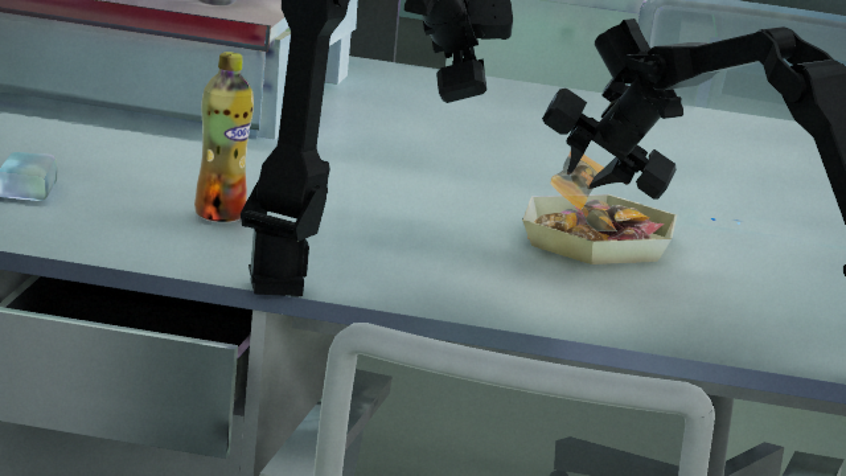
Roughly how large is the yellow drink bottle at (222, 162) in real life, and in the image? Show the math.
Actual size ~ 20.1 cm
Opposite edges: (219, 221), (229, 71)
Apparent size = sqrt((229 - 219)**2 + (221 - 71)**2) = 150 px
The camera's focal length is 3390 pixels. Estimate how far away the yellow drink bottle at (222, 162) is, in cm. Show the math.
Distance = focal length * actual size / apparent size = 3390 * 20.1 / 150 = 454.3 cm
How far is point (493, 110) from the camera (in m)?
5.16
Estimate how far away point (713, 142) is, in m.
5.10
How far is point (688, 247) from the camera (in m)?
4.57
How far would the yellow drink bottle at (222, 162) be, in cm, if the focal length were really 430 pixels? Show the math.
Distance = focal length * actual size / apparent size = 430 * 20.1 / 150 = 57.6 cm
